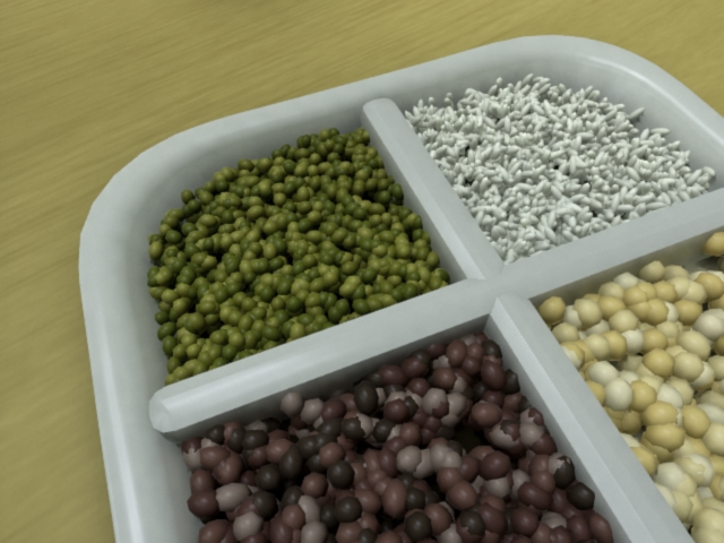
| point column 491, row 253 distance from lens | 12.2 centimeters |
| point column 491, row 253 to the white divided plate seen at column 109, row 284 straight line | 8.6 centimeters |
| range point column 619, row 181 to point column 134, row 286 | 12.6 centimeters |
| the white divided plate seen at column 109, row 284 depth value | 11.8 centimeters |
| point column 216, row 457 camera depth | 10.0 centimeters |
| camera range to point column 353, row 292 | 12.2 centimeters |
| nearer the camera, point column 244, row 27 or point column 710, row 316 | Point column 710, row 316 |
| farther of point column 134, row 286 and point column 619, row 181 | Point column 619, row 181 |
